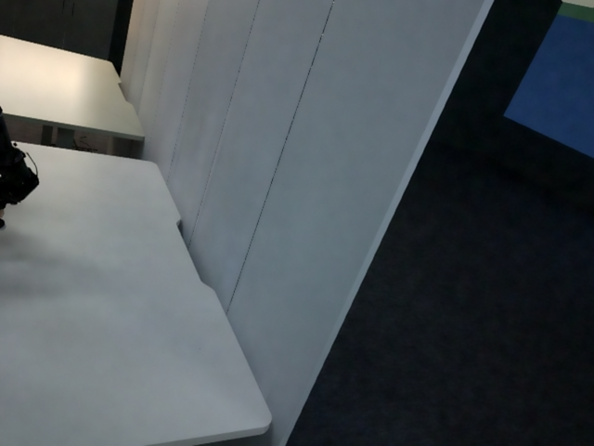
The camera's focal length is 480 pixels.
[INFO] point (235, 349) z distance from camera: 1.24 m
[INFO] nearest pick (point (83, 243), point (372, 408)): Point (83, 243)
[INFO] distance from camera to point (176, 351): 1.17 m
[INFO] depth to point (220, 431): 1.01 m
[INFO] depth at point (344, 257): 0.91 m
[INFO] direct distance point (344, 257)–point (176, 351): 0.52 m
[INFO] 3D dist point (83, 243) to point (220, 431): 0.73 m
